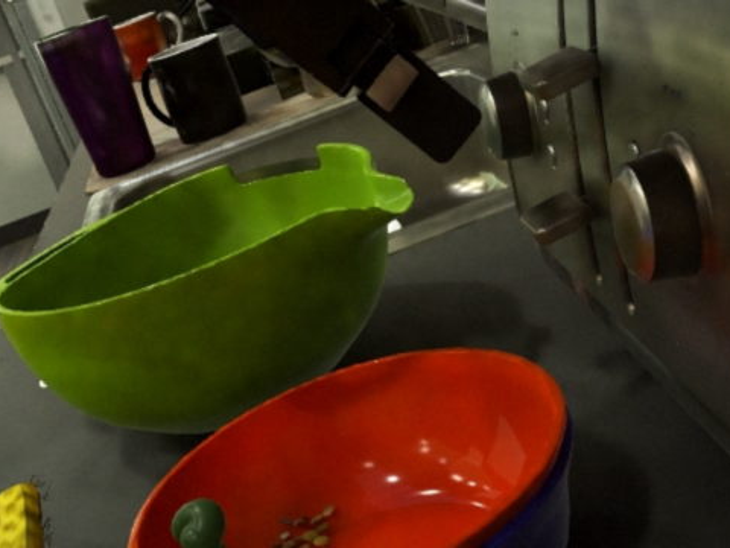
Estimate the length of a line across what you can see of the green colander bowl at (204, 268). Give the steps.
Real size ≈ 17.9 cm
Edge pixels: (44, 383), (413, 193)
Apparent size = sqrt((413 - 44)^2 + (383 - 193)^2) = 415 px
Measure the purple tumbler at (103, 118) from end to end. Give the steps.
Real size ≈ 16.1 cm
Edge pixels: (70, 27), (124, 174)
Apparent size = sqrt((124 - 70)^2 + (174 - 27)^2) = 157 px
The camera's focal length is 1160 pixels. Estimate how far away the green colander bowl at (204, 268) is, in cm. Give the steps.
Depth = focal length * real size / apparent size = 1160 * 17.9 / 415 = 50.0 cm
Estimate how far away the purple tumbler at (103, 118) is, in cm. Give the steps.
Depth = focal length * real size / apparent size = 1160 * 16.1 / 157 = 119.0 cm
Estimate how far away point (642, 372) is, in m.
0.46
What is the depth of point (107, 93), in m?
1.21
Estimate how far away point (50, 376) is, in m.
0.50
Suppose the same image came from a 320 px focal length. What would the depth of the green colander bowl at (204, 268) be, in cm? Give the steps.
Depth = focal length * real size / apparent size = 320 * 17.9 / 415 = 13.8 cm
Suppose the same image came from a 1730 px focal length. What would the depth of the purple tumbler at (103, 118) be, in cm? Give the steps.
Depth = focal length * real size / apparent size = 1730 * 16.1 / 157 = 177.4 cm
